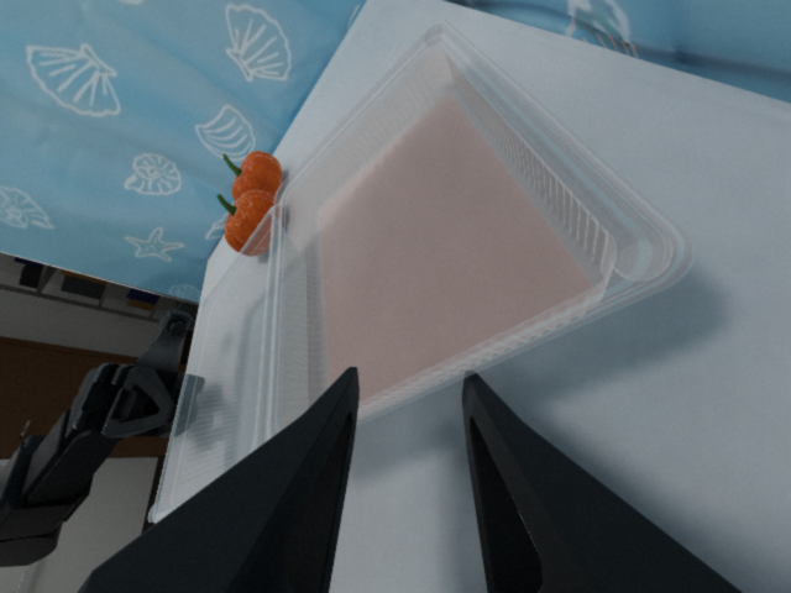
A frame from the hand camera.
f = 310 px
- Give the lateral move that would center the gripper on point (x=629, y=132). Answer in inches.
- Just about 3 inches to the right.
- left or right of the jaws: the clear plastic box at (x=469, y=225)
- I'd say right.
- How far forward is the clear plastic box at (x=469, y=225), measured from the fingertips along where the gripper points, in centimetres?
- That'd be 8 centimetres.
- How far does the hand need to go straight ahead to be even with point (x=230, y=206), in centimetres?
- Something like 30 centimetres.
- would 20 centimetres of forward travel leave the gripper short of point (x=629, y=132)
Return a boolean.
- False
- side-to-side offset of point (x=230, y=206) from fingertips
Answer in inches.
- I'd say 9 inches to the left.
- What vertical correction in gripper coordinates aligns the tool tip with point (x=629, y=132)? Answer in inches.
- You'd move 3 inches up.
